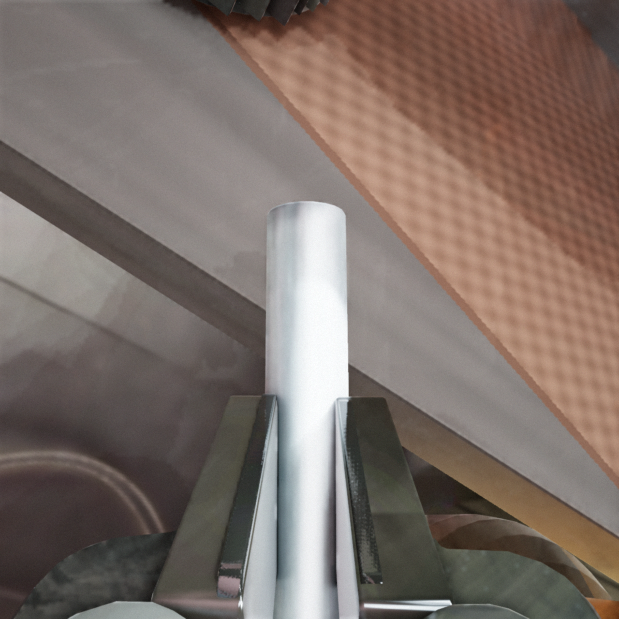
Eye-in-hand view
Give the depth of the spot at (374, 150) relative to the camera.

Approximately 20.4 centimeters.

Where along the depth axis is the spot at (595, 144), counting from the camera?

The camera is 32.4 centimeters from the spot at (595, 144).

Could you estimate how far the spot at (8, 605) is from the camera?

It's about 30.9 centimeters away.

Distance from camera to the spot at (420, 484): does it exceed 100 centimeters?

no

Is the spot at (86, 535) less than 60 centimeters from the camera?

yes

